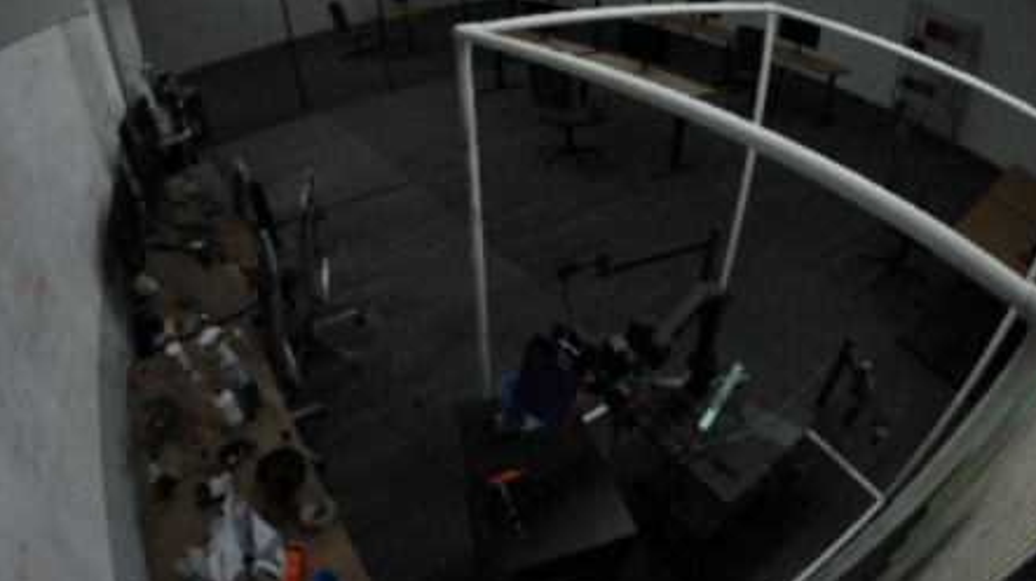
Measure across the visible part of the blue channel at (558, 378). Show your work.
True span ≈ 12.6 cm
Endpoints: (522, 360), (583, 391)
Span in pixels = √((583 − 522)² + (391 − 360)²) = 68 px
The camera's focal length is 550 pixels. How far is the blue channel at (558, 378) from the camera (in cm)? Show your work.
Depth = focal length × true span ÷ span in pixels = 550 × 12.6 ÷ 68 = 101.9 cm
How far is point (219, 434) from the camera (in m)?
1.778
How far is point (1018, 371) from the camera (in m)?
0.391
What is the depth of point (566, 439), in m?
1.370
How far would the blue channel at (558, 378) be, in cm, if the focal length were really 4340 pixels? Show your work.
Depth = focal length × true span ÷ span in pixels = 4340 × 12.6 ÷ 68 = 804.2 cm
